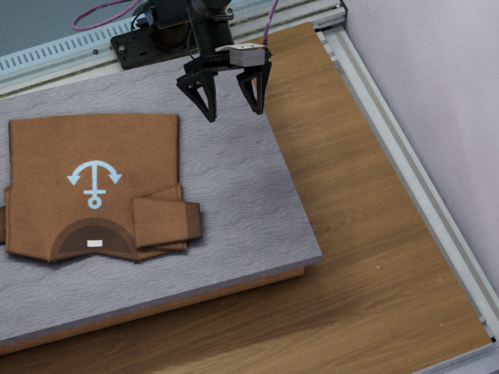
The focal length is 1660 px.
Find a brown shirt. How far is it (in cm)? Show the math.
Position in the image: (74, 185)
Edge pixels: (6, 187), (181, 187)
Span in pixels = 181 - 6 = 175 px
Physical span ~ 27.7 cm
Distance = focal length * physical span / span in pixels = 1660 * 27.7 / 175 = 262.8 cm
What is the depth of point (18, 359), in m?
2.553
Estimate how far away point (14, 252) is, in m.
2.551
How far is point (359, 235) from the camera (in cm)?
271.0
